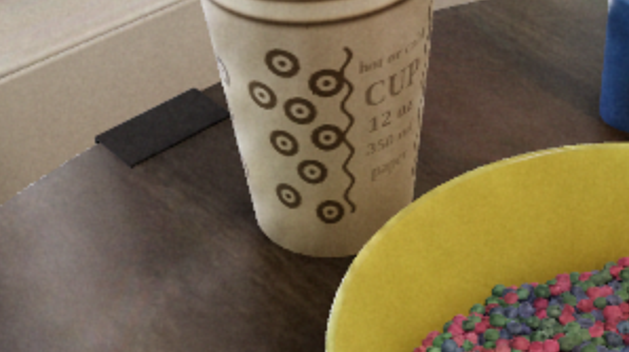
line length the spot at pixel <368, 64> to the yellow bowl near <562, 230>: 8.3 centimetres.
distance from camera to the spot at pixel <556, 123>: 57.5 centimetres.
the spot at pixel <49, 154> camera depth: 101.8 centimetres.
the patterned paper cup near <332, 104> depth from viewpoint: 46.8 centimetres.
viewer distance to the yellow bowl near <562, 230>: 45.9 centimetres.
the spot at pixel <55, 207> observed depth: 55.4 centimetres.
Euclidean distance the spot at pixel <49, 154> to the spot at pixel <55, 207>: 47.3 centimetres.
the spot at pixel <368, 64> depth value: 46.0 centimetres.
